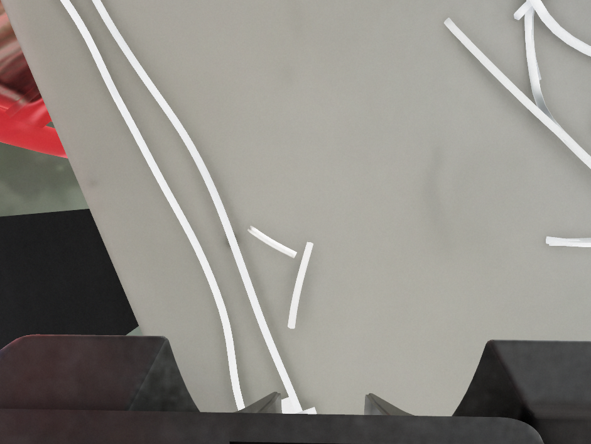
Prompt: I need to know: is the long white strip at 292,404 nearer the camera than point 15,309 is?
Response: Yes.

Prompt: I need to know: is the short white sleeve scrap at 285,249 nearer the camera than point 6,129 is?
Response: Yes.

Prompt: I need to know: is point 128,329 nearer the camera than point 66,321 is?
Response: No.

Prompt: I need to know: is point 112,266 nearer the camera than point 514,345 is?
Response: No.

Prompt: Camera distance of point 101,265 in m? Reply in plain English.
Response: 0.463 m, roughly.

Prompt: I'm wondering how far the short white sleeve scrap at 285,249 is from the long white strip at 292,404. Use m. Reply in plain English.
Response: Estimated: 0.090 m.

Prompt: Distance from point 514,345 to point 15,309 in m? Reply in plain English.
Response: About 0.374 m.

